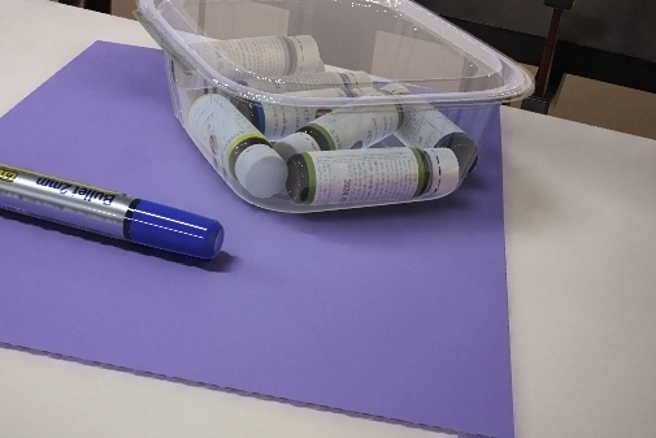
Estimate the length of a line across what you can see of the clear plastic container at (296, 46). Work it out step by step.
Actual span ≈ 17.3 cm
Edges: (170, 96), (528, 96)
Apparent span = 528 - 170 = 358 px
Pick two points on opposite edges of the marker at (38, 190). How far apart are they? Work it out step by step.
Actual span ≈ 1.8 cm
Edges: (32, 216), (43, 174)
Apparent span = sqrt((43 - 32)^2 + (216 - 174)^2) = 43 px
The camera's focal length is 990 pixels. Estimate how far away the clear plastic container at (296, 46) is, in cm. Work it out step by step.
Depth = focal length * actual span / apparent span = 990 * 17.3 / 358 = 47.8 cm
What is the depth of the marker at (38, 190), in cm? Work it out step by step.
Depth = focal length * actual span / apparent span = 990 * 1.8 / 43 = 41.4 cm
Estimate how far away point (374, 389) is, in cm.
33.7
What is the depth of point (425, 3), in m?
0.719
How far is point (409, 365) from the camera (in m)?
0.351
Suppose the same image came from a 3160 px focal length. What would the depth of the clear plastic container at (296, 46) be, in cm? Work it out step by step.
Depth = focal length * actual span / apparent span = 3160 * 17.3 / 358 = 152.7 cm
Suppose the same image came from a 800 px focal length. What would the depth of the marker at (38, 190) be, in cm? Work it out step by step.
Depth = focal length * actual span / apparent span = 800 * 1.8 / 43 = 33.5 cm
